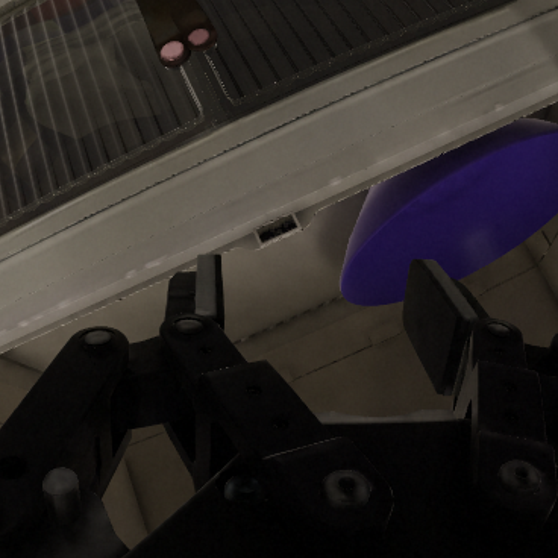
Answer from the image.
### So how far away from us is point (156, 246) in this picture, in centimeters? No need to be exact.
I'd estimate 30 centimeters.

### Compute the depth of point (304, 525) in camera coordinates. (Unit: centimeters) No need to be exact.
It's about 7 centimeters away.

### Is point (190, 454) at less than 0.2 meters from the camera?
Yes

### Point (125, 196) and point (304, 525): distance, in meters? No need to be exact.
I'd say 0.27 meters.

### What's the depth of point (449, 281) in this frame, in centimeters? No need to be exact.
Estimated at 15 centimeters.

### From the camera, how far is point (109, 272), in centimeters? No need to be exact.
I'd estimate 30 centimeters.

